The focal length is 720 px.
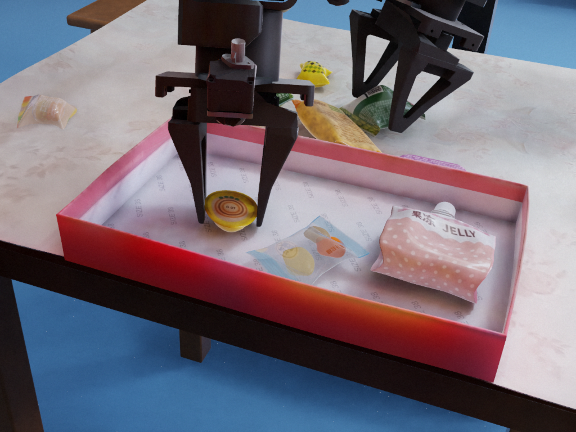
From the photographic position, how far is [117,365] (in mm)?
1184

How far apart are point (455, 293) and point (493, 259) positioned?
0.032m

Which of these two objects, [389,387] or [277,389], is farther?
[277,389]

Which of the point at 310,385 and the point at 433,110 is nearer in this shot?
the point at 433,110

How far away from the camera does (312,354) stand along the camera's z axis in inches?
20.60

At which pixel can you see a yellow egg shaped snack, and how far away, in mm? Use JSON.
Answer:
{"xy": [226, 208], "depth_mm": 503}

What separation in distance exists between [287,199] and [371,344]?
6.40 inches

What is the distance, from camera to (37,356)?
119.1 centimetres

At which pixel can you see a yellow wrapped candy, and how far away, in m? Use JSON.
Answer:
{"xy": [320, 72], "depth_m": 0.724}

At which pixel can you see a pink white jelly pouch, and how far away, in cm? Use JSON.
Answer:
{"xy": [446, 238], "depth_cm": 46.7}

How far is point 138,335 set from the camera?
4.082 feet

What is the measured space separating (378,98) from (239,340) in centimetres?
25.5

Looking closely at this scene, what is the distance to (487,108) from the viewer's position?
27.90 inches

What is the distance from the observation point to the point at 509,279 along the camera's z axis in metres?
0.482

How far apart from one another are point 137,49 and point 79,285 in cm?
30.6

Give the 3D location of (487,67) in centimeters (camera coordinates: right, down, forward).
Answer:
(22.1, -16.5, 79.8)

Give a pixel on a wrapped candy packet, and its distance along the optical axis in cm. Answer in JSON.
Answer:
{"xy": [40, 104], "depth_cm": 61.8}

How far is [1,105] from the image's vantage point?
63.9cm

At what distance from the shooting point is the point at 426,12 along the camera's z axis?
587 millimetres

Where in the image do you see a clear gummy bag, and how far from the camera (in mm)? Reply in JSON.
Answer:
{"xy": [307, 243], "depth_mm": 468}

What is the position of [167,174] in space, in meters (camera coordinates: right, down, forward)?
(-0.096, -0.033, 0.574)

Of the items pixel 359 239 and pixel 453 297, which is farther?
pixel 359 239
